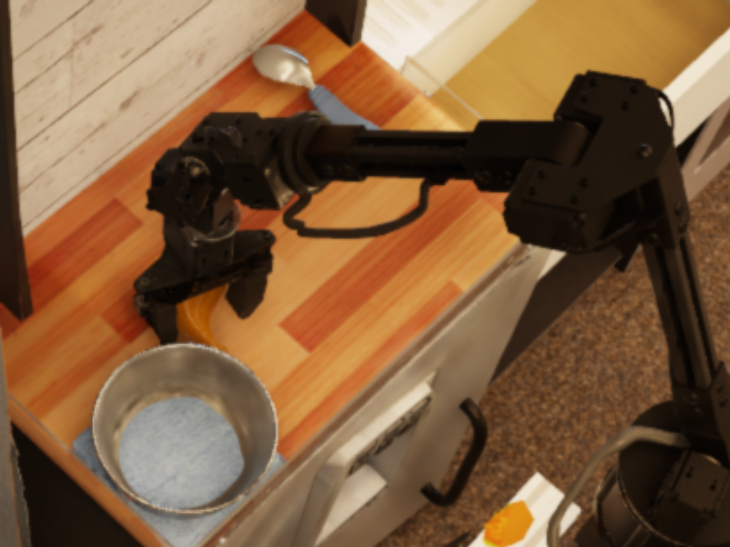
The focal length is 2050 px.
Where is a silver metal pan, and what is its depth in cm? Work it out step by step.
Pixel: (182, 366)
Opposite edges: (103, 469), (265, 388)
Apparent span = √((265 − 103)² + (469 − 388)²) = 181 px
Real span ≈ 11.8 cm
Distance from the camera = focal length × real span / apparent span = 2050 × 11.8 / 181 = 133.6 cm
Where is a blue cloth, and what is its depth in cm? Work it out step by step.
Pixel: (161, 462)
Opposite edges: (126, 480), (231, 427)
Apparent span = √((231 − 126)² + (480 − 427)²) = 118 px
Real span ≈ 7.7 cm
Distance from the camera = focal length × real span / apparent span = 2050 × 7.7 / 118 = 133.8 cm
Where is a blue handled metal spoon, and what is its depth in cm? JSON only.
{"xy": [296, 73], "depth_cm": 147.8}
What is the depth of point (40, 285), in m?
1.38
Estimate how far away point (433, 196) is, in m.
1.47
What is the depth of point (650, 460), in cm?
127.9
